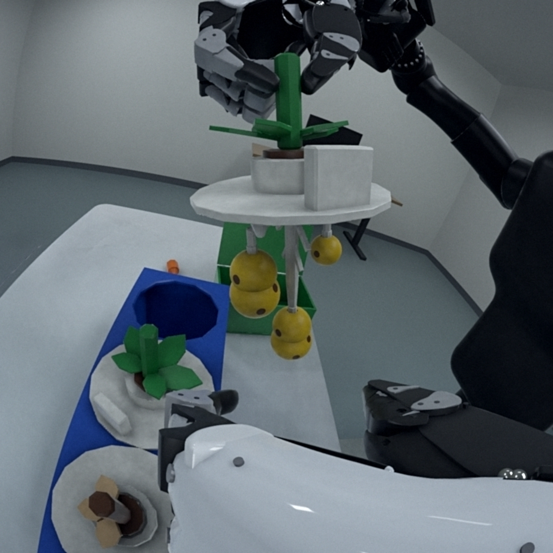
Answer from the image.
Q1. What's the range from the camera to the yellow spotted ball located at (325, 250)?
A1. approx. 16.0cm

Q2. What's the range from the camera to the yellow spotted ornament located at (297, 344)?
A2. approx. 17.9cm

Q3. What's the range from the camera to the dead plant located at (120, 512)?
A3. approx. 7.8cm

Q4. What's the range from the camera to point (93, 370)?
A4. approx. 18.6cm

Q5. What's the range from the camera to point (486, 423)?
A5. approx. 6.1cm

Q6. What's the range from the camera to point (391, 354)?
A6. approx. 169.0cm

